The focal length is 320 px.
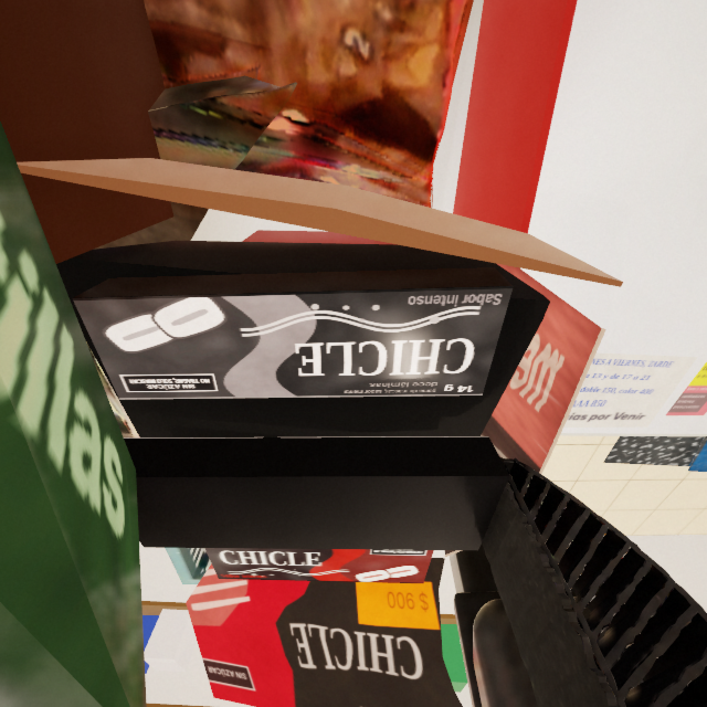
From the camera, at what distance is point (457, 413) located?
107 mm

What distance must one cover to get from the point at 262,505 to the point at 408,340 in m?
0.054

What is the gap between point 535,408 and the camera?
95mm

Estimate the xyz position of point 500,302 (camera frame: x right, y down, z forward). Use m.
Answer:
(0.033, -0.011, 0.071)

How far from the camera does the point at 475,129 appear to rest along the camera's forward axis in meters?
0.133

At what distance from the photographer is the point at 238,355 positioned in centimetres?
7.8

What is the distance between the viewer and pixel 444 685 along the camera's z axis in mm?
128

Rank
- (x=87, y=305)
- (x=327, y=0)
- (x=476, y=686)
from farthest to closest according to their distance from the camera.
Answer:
(x=476, y=686) > (x=327, y=0) > (x=87, y=305)

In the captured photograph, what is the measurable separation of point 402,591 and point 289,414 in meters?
0.106

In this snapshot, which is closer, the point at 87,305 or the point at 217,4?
the point at 87,305

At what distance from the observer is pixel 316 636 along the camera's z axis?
0.463 feet

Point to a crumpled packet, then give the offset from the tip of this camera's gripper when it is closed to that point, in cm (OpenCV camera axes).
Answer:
[217, 114], offset (-2.6, -9.7, -1.1)

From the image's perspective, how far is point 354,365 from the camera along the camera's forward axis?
0.080 meters

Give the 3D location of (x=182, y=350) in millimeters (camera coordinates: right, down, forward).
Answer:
(-41, -1, 77)

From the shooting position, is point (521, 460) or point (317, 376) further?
point (521, 460)

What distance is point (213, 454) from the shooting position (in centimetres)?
8.0

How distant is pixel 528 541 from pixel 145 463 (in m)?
0.088

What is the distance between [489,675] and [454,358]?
0.406 m
